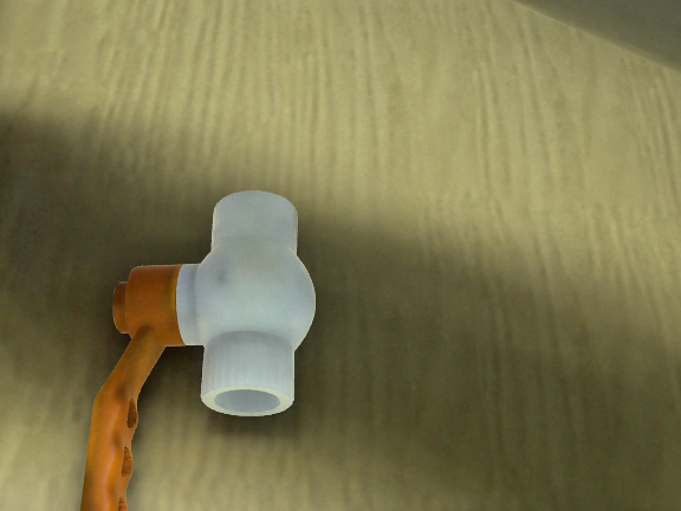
### From the camera, how far is point 342,44? No need to be exact. Tell me briefly.
About 16 inches.

### how far is point 342,44 from point 430,270 in real life
No need to be exact. Tell me briefly.
Just about 4 inches.

### What distance separates point 430,270 from the camera? No need to be exact. Answer in a sentence.
The camera is 14 inches from point 430,270.

### what is distance of point 624,483 to the camera
No need to be exact. Tell me briefly.
13 inches.

### am i right that point 557,179 is further from camera than point 555,497
(yes/no)
yes

### Point 347,312 to point 596,40, how far? No need to be exact. Tell me briefly.
Around 7 inches.

